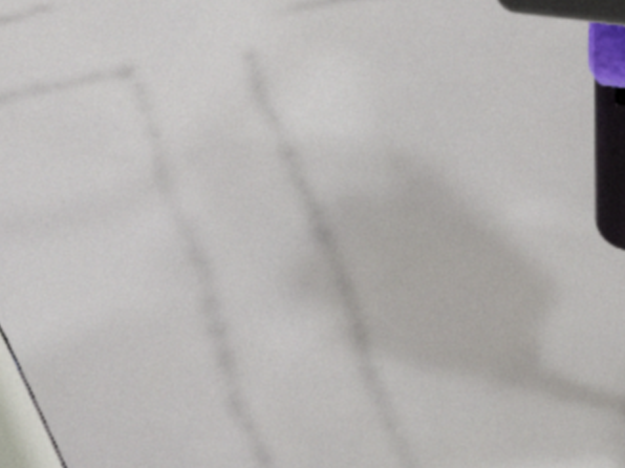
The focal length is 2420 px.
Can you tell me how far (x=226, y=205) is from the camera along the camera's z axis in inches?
13.23

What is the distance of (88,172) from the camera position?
0.35m

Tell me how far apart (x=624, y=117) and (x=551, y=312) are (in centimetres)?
7.2

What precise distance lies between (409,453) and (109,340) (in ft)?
0.15

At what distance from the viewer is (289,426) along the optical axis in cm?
30.8

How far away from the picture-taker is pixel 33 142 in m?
0.35

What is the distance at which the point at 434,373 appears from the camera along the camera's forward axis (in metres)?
0.31

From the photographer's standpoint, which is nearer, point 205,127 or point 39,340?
point 39,340

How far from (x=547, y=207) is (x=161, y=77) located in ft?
0.21

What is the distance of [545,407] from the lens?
310 mm

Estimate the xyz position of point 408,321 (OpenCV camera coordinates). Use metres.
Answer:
(0.013, 0.012, 0.319)

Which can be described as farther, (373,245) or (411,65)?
(411,65)

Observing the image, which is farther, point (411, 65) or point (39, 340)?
point (411, 65)

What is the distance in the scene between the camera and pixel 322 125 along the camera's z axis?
13.51 inches

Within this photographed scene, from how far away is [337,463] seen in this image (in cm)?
30.4

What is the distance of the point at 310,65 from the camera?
0.35 metres

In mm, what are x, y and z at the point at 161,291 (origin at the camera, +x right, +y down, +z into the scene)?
(-20, 8, 329)

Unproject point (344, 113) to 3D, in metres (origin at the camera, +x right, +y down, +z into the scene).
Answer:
(0.005, -0.017, 0.344)

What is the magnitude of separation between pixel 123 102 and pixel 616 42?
13.6 cm

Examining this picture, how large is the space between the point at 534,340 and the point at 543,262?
13mm

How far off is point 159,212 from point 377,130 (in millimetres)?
33
